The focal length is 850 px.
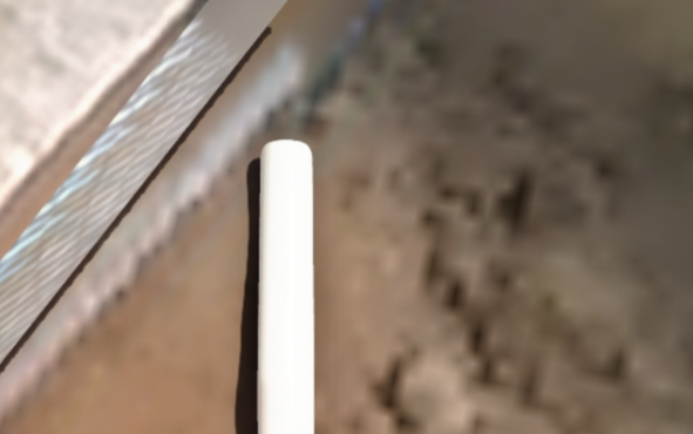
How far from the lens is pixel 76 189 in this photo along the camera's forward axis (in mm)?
126

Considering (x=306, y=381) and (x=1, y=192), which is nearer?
(x=1, y=192)

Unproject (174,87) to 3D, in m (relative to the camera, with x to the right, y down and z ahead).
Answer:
(-0.027, -0.020, 0.133)

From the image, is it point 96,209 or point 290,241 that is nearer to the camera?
point 96,209

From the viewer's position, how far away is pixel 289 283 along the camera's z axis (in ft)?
0.583

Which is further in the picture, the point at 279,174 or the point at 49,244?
the point at 279,174

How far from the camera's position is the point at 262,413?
17.4 cm

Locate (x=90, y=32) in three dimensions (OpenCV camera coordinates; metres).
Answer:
(-0.037, -0.027, 0.124)

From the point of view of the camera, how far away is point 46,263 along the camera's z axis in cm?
13.4

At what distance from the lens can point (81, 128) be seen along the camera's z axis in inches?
4.81

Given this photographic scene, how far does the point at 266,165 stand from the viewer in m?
0.185

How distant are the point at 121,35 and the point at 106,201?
29mm

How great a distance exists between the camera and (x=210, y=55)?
0.450 ft

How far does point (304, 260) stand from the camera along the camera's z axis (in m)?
0.180

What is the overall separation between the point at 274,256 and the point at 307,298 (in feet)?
0.037
